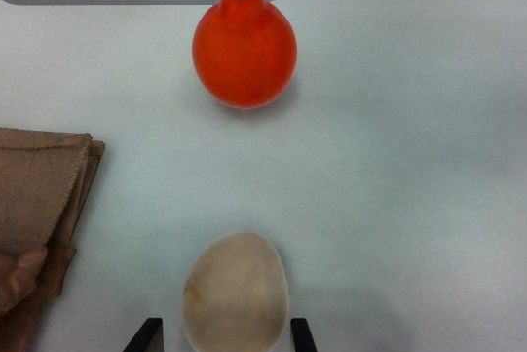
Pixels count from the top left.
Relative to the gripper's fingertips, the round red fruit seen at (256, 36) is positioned 1.2cm to the right, 15.6cm up and 6.1cm forward.
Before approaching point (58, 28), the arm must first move 22.1cm to the left and 23.0cm up.
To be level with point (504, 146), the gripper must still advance 9.9cm.
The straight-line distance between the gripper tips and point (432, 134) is 22.2cm.
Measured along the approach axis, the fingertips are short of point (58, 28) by 17.5cm.
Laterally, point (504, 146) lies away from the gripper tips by 22.6cm to the right.
